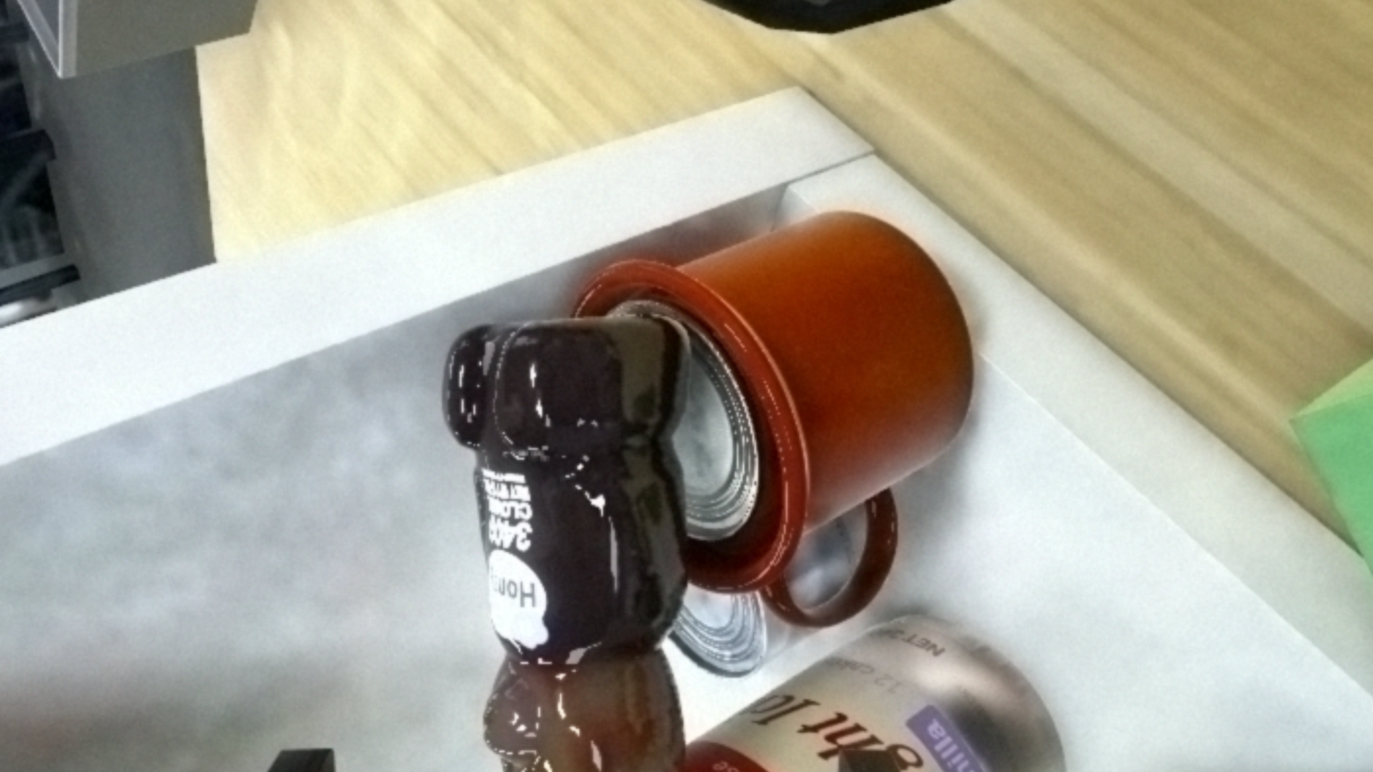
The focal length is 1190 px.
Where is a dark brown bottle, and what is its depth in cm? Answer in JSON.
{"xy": [605, 458], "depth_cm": 26.9}
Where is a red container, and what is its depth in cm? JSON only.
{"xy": [835, 289], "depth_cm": 29.9}
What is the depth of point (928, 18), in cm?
33.7
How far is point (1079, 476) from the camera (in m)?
0.31
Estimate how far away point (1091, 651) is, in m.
0.33
